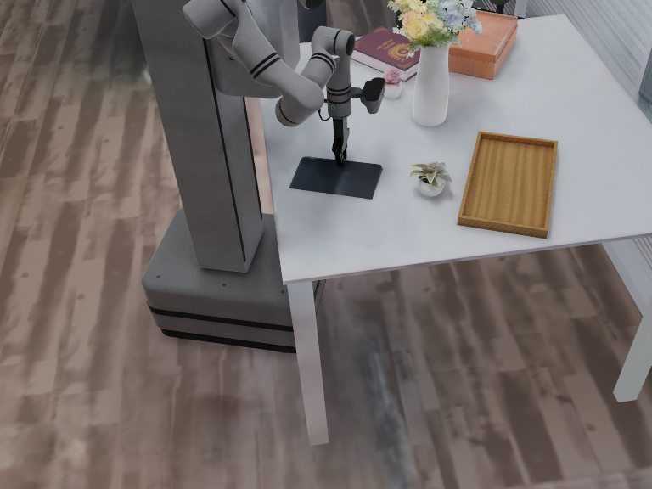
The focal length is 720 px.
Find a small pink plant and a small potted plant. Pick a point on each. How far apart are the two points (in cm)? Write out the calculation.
Small pink plant: pixel (396, 87), depth: about 202.1 cm
Small potted plant: pixel (429, 181), depth: about 167.5 cm
Offset in the image plane: about 29.6 cm
Depth offset = 202.1 - 167.5 = 34.6 cm
Distance = sqrt(offset in the image plane^2 + depth offset^2) = sqrt(29.6^2 + 34.6^2) = 45.5 cm
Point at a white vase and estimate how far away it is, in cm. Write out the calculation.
Pixel: (429, 103)
Opposite edges: (415, 83), (448, 86)
Apparent span = sqrt((448 - 415)^2 + (86 - 83)^2) = 33 px
Real span: about 8.8 cm
Distance from the camera = focal length * real span / apparent span = 720 * 8.8 / 33 = 192.0 cm
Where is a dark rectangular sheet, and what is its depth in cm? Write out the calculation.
Pixel: (323, 177)
Opposite edges: (296, 171), (378, 182)
Apparent span = sqrt((378 - 296)^2 + (182 - 171)^2) = 83 px
Real span: about 21.1 cm
Distance from the camera = focal length * real span / apparent span = 720 * 21.1 / 83 = 183.0 cm
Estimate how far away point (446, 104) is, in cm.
191.6
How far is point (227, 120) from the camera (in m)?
1.908
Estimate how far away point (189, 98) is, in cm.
179.8
